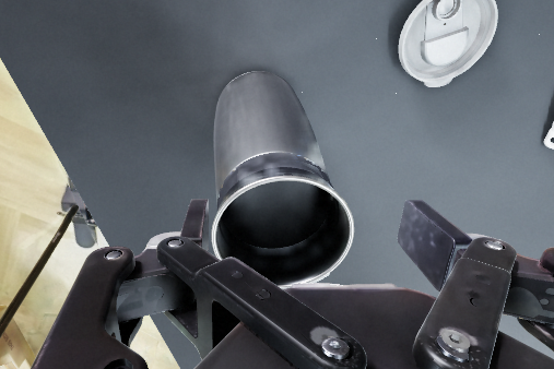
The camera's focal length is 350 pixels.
Only counting the approach direction, the silver flask seen at (305, 243) is forward of the fingertip plane by 6.2 centimeters.
The distance separating the flask lid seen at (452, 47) from the fingertips is 30.3 centimeters.
Lining my fingers up with the silver flask seen at (305, 243) takes a sideways move of 2.1 centimeters to the right.
The lateral offset of the surface at (80, 34) from the gripper fingertips is 18.6 centimeters to the left.
